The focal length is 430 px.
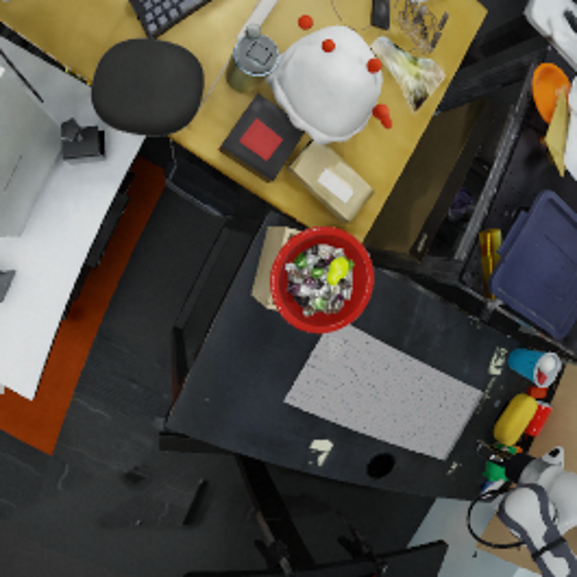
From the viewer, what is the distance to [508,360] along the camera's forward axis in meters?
1.065

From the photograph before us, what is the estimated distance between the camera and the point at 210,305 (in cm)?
156.6

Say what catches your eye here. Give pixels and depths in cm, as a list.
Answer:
- light grey speckled sheet (351,366): 92.6 cm
- black round case (149,75): 64.7 cm
- yellow sponge (514,423): 100.8 cm

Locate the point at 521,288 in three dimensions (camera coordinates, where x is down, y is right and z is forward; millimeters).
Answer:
(17, 527, 883)

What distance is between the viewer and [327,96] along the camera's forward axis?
0.646 metres

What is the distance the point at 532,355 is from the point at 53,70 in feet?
4.330

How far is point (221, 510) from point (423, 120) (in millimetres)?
1703

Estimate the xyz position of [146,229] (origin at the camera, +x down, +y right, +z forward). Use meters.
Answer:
(-0.193, -0.503, 1.462)

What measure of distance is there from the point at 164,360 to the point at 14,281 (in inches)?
32.05

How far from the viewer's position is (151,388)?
5.107 ft

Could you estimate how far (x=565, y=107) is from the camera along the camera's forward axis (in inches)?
33.17

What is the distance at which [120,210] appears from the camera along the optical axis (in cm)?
88.0

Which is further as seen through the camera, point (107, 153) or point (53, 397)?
point (53, 397)

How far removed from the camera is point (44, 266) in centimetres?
80.7

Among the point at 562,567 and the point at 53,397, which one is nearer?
the point at 562,567

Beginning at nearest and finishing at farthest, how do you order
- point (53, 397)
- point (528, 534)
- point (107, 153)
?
1. point (528, 534)
2. point (107, 153)
3. point (53, 397)

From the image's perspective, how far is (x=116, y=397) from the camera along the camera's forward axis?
1.526 metres

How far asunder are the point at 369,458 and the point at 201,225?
37.95 inches
